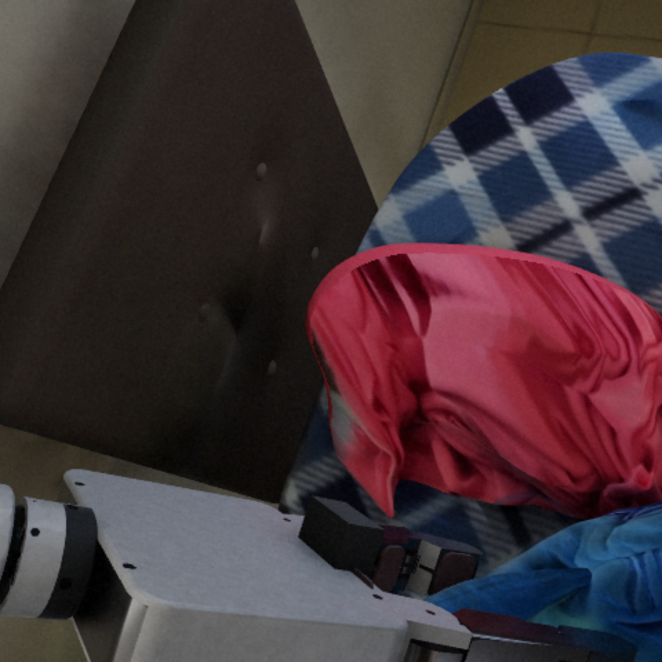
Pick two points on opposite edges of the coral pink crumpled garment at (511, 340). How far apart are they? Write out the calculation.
True span ≈ 20.0 cm
Edge pixels: (511, 251), (511, 504)
Apparent span = 504 − 251 = 253 px
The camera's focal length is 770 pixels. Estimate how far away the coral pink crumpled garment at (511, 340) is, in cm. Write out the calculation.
Depth = focal length × true span / apparent span = 770 × 20.0 / 253 = 60.9 cm
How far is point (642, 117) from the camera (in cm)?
64.1
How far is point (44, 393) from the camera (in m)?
0.506
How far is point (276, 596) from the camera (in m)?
0.310
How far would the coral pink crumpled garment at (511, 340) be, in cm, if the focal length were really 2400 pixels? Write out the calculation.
Depth = focal length × true span / apparent span = 2400 × 20.0 / 253 = 189.7 cm
